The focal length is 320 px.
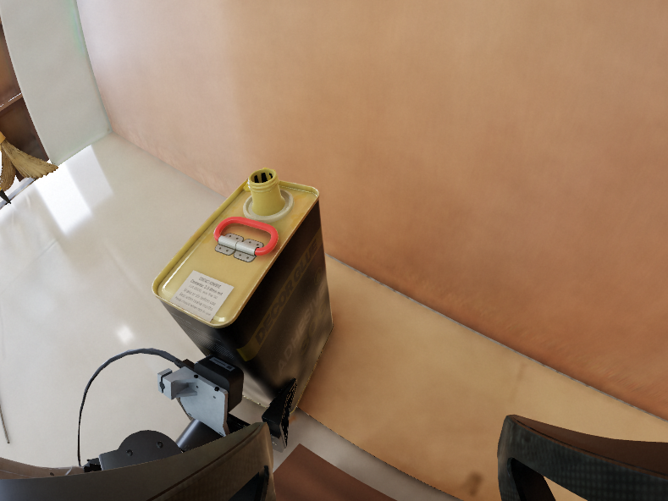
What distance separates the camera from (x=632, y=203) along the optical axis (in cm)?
19.9

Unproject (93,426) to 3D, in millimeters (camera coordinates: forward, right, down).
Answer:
(360, -392, 285)

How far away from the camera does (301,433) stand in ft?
1.229

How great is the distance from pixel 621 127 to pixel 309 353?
41.9 centimetres

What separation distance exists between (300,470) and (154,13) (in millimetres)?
774

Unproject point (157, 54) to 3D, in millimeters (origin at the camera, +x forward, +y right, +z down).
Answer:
(544, -403, -426)

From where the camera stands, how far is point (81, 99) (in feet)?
3.159

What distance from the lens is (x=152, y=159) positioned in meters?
0.907

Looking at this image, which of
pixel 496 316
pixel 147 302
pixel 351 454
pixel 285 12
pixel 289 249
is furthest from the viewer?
pixel 147 302

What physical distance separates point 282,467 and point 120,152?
1.226m

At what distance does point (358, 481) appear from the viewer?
0.528 feet

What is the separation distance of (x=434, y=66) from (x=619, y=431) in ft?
1.869

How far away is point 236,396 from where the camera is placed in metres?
0.260

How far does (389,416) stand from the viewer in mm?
379

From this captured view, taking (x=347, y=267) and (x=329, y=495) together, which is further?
(x=347, y=267)

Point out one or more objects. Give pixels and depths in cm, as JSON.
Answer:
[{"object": "yellow tripod", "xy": [3, 196], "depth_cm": 80.7}, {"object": "grass broom", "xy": [32, 166], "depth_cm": 91.3}]

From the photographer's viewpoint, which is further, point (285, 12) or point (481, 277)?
point (481, 277)

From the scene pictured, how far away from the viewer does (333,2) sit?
0.880 feet
